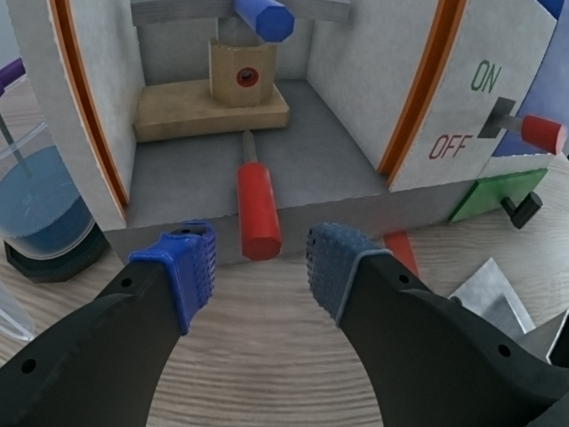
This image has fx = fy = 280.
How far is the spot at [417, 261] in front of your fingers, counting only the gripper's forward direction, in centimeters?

4.4 centimeters.

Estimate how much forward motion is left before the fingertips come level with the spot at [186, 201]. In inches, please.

1.2 inches.

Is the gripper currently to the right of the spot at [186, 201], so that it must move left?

Yep.

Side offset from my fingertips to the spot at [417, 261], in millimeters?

110 millimeters to the right.

